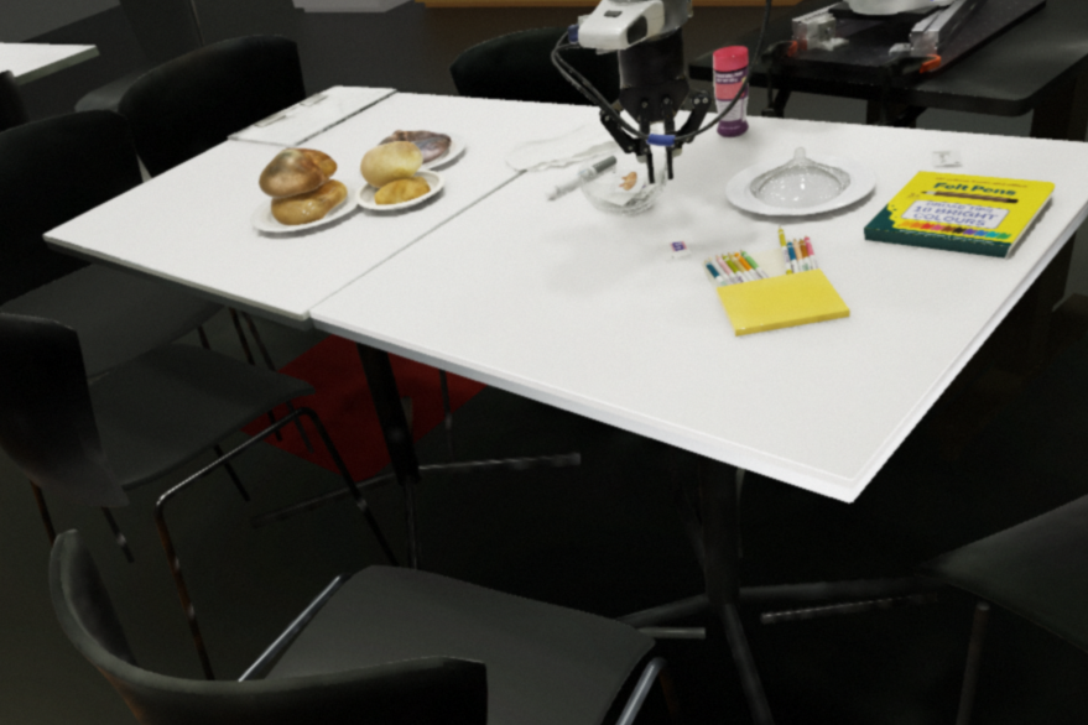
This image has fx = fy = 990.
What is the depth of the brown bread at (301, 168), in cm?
156.1
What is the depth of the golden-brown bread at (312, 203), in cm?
157.4
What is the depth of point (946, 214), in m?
1.149
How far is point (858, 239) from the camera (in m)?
1.182
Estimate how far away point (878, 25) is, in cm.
171.0
